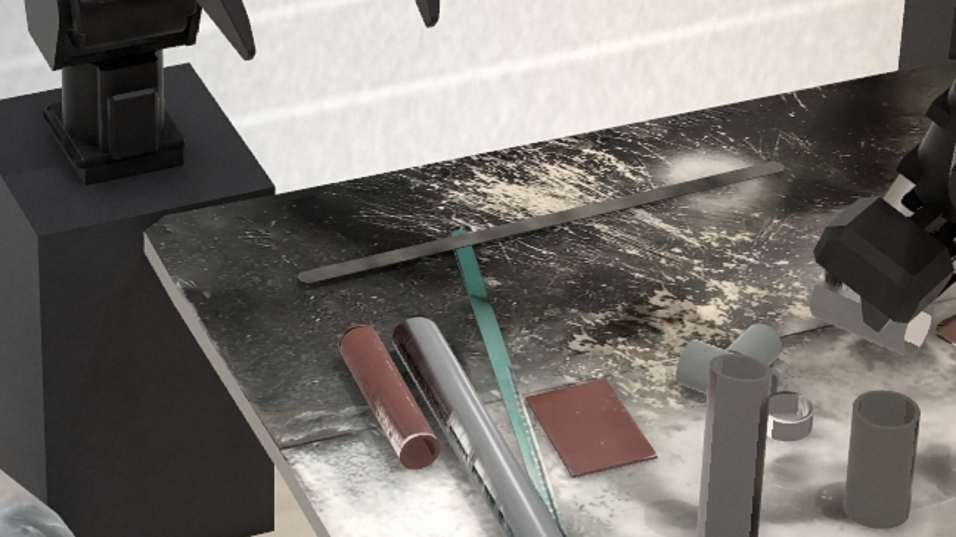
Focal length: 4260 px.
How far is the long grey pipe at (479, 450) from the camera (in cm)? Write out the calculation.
Actual size ~ 2.4 cm
Edges: (461, 461), (502, 437)
Size in pixels = sqrt((502 - 461)**2 + (461 - 437)**2) = 48 px
Distance = focal length * actual size / size in pixels = 4260 * 2.4 / 48 = 213.0 cm
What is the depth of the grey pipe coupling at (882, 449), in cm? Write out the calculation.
Actual size ~ 7.0 cm
Edges: (874, 528), (888, 391)
Size in pixels = sqrt((888 - 874)**2 + (528 - 391)**2) = 138 px
Distance = focal length * actual size / size in pixels = 4260 * 7.0 / 138 = 216.1 cm
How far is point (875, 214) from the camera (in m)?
2.156
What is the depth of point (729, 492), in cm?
210.9
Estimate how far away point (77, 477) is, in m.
2.446
